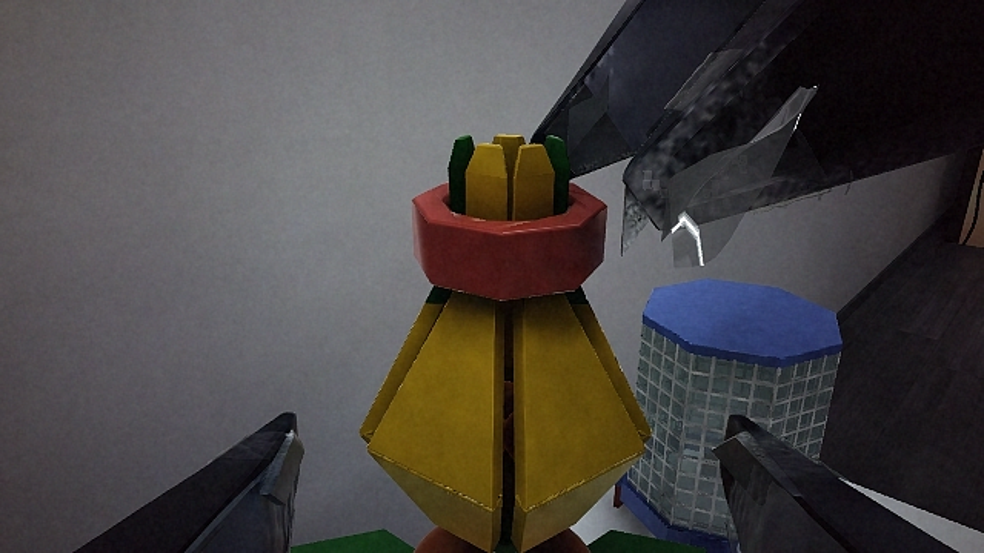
Q: What's the fingertip-to-target distance if the target is the spot at pixel (x=703, y=331)?
A: 15.9 centimeters
Q: would 10 centimeters of forward travel leave the gripper short of the spot at pixel (x=3, y=363)
A: yes
Q: Give me the side offset to the spot at pixel (x=3, y=363), measured from the fingertips.
A: 30.6 centimeters left
Q: Looking down the gripper's axis, how far ahead of the tips is the spot at pixel (x=180, y=86)?
A: 39.3 centimeters
Q: Tell me the sideways offset of the spot at pixel (x=180, y=86) relative to the end effector.
A: 21.4 centimeters left
